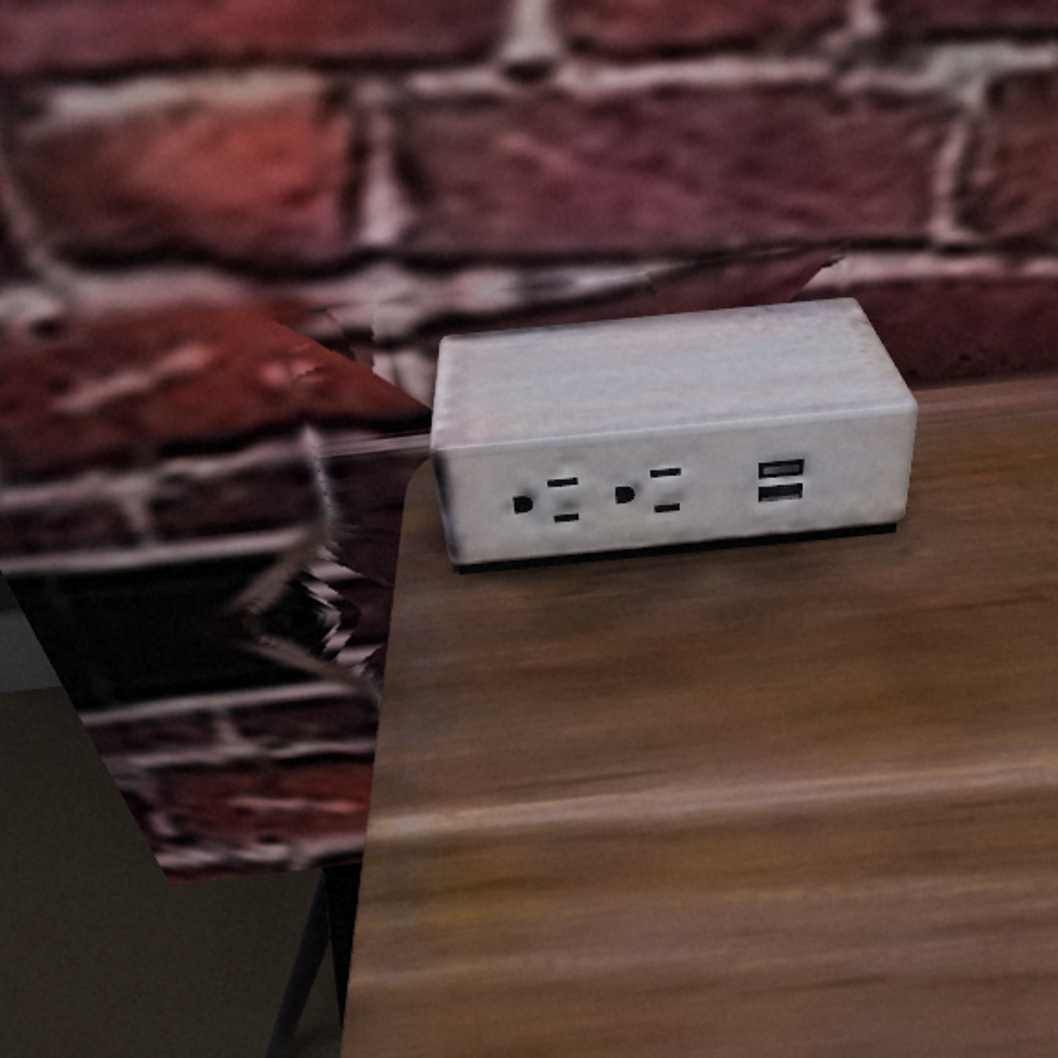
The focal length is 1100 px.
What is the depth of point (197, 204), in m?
0.33
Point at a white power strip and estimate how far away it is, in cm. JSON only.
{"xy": [619, 417], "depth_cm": 31.4}
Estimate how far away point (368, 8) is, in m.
0.32
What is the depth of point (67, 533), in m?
0.41
